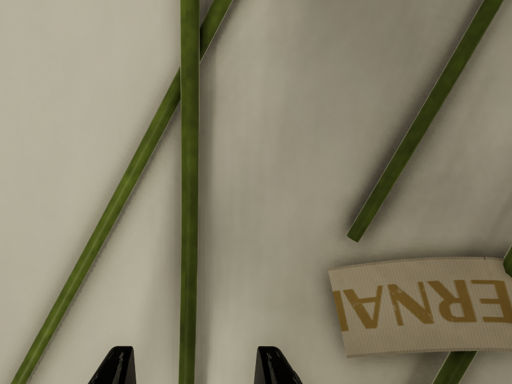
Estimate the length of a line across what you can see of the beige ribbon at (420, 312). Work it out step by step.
Physical span ~ 2.4 cm
Edges: (419, 258), (422, 352)
Span in pixels = sqrt((422 - 419)**2 + (352 - 258)**2) = 94 px
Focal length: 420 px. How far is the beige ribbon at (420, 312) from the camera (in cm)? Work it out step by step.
Distance = focal length * physical span / span in pixels = 420 * 2.4 / 94 = 10.7 cm
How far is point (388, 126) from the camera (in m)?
0.13
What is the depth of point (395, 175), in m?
0.12
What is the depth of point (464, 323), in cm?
10.6
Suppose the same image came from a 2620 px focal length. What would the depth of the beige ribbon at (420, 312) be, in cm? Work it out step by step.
Distance = focal length * physical span / span in pixels = 2620 * 2.4 / 94 = 66.9 cm
